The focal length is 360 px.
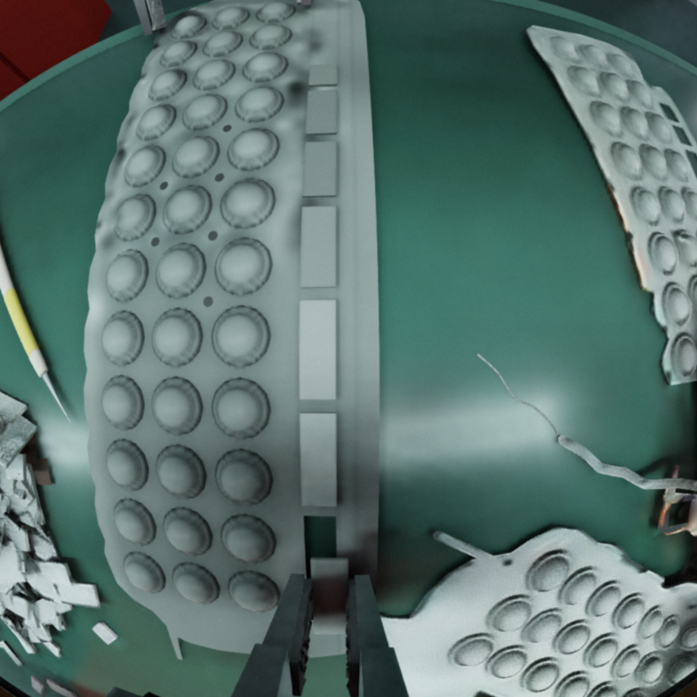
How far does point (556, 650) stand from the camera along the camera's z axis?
0.10 m

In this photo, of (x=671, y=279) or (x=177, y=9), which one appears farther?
(x=177, y=9)

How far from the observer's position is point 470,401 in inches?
4.43

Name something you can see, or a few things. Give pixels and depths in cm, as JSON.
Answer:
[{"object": "gray molded sheet", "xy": [157, 456], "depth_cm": 10.9}]

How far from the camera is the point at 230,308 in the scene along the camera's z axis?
11.1 cm

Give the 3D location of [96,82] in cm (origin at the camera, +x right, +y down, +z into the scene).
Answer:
(-13.4, -14.3, 12.0)

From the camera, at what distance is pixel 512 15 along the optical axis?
0.402ft

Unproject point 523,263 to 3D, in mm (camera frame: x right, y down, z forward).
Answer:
(62, -30, 115)

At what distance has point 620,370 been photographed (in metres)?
0.11

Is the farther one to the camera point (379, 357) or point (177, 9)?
point (177, 9)

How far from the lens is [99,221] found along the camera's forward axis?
0.373 ft

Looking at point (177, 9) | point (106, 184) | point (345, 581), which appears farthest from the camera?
point (177, 9)

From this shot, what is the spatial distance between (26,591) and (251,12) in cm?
31.8

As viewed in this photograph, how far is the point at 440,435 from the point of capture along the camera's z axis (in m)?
0.11

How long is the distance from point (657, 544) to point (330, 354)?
182 millimetres

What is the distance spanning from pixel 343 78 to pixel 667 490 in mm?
223

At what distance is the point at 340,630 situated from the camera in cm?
9.3

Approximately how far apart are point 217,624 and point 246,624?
0.51 inches
